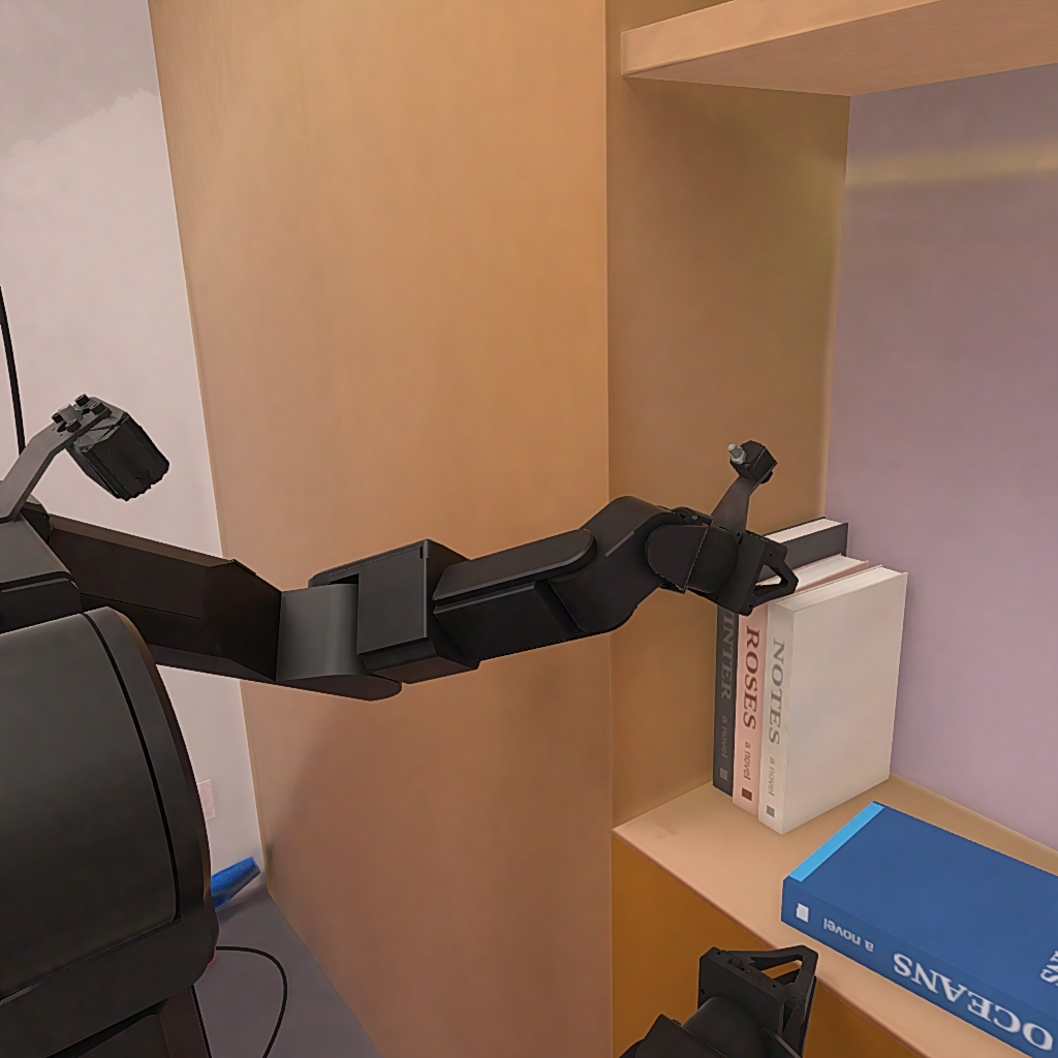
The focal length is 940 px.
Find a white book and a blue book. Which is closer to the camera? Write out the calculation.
White book: pixel (853, 662), depth ≈ 91.8 cm
Blue book: pixel (930, 922), depth ≈ 73.6 cm
Compare the depths: 73.6 < 91.8
Closer to the camera: blue book
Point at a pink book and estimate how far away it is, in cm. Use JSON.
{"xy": [746, 683], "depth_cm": 91.9}
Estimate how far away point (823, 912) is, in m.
0.766
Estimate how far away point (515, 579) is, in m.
0.745
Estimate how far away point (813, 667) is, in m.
0.883
